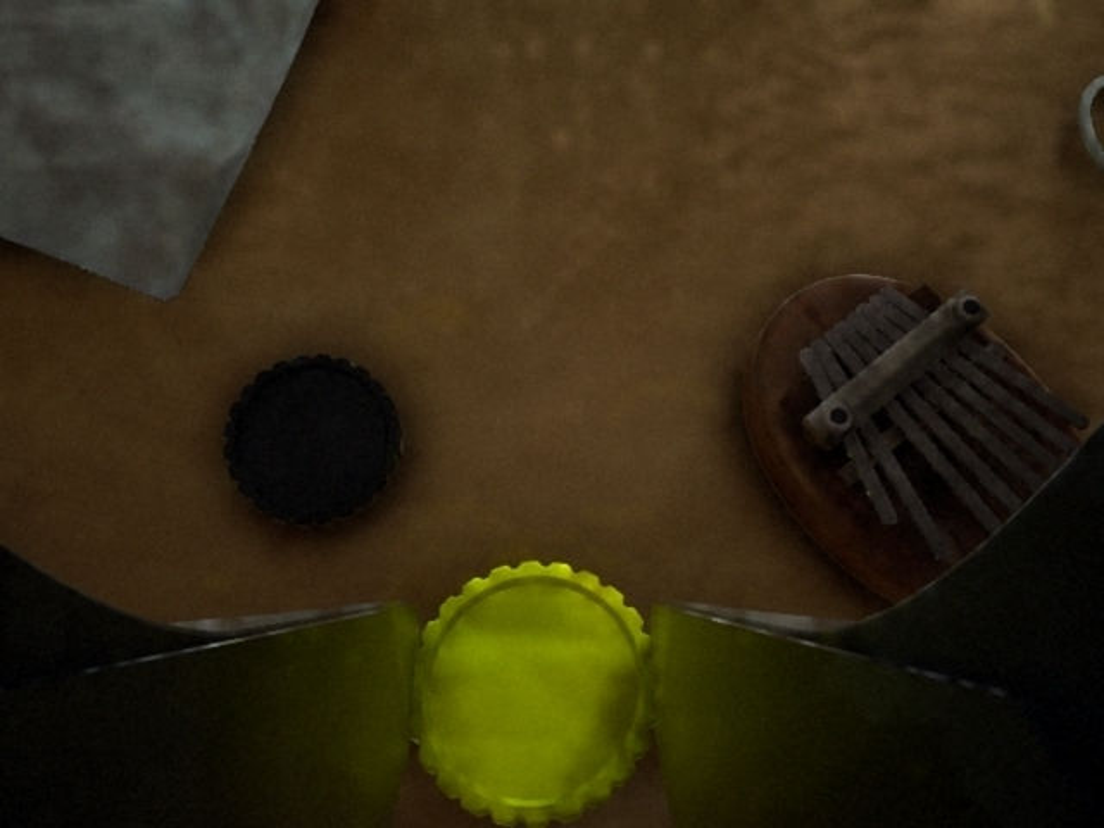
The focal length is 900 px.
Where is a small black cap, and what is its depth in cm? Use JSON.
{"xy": [340, 442], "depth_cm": 16.8}
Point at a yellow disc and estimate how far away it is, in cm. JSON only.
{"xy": [497, 697], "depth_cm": 11.6}
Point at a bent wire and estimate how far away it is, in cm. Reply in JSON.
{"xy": [1085, 104], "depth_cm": 19.9}
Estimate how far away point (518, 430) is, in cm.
17.6
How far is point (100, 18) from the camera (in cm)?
19.0
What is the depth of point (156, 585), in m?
0.16
